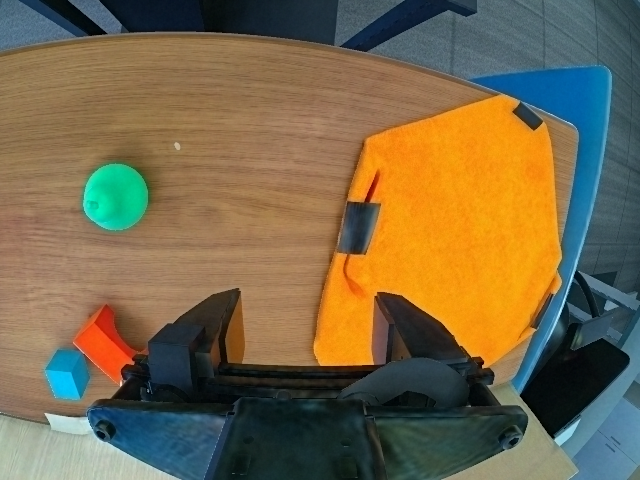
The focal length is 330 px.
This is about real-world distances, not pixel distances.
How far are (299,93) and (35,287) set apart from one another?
249 mm

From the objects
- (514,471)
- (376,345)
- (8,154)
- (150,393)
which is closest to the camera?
(150,393)

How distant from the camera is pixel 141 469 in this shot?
0.220 metres

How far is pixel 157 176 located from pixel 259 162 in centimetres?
6.9

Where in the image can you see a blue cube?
[61, 370]

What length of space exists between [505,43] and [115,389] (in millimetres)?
1431

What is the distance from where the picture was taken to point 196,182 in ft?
0.680

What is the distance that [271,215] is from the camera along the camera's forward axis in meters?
0.228

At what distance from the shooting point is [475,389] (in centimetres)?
7.1

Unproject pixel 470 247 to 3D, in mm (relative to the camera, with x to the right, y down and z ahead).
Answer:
(136, 7, 280)

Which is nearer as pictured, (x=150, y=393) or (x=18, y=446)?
(x=150, y=393)

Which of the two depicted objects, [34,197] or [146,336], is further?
[146,336]

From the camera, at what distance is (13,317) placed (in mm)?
190

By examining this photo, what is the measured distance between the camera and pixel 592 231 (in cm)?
140.9

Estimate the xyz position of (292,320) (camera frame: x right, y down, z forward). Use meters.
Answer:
(-0.022, 0.063, 0.256)

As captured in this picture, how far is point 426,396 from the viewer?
68mm

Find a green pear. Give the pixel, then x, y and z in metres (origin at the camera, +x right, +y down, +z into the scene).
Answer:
(128, 196), at (-0.108, -0.025, 0.166)

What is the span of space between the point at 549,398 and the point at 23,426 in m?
1.198

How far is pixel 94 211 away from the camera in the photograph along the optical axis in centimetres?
14.7
